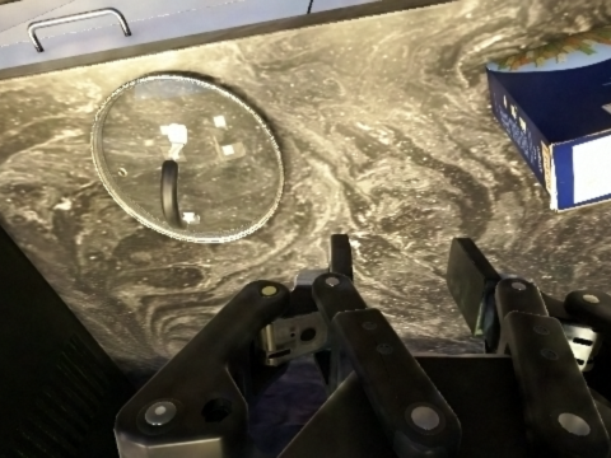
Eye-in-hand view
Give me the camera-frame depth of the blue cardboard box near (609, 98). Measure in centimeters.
22.5

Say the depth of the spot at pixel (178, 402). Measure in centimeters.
8.1

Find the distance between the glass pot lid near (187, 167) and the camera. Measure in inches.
13.9

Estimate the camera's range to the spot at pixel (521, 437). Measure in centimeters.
7.6

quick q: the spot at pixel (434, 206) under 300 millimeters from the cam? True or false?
false

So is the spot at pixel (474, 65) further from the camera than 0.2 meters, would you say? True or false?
true

